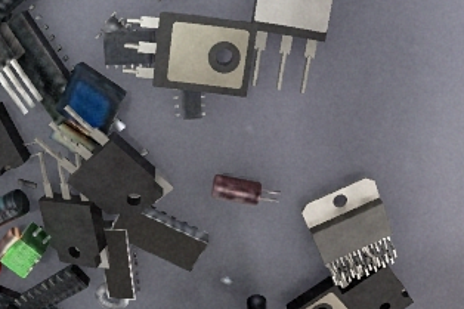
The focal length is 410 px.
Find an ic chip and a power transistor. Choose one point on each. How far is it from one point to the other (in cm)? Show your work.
Ic chip: at (167, 237), depth: about 10.1 cm
Power transistor: at (290, 18), depth: about 8.0 cm
Difference across the image: about 5.5 cm
Depth difference = 10.1 - 8.0 = 2.1 cm
Straight-line distance = sqrt(difference across the image^2 + depth difference^2) = sqrt(5.5^2 + 2.1^2) = 5.9 cm
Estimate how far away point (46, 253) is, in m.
0.108
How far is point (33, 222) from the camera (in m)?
0.103
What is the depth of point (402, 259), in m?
0.113
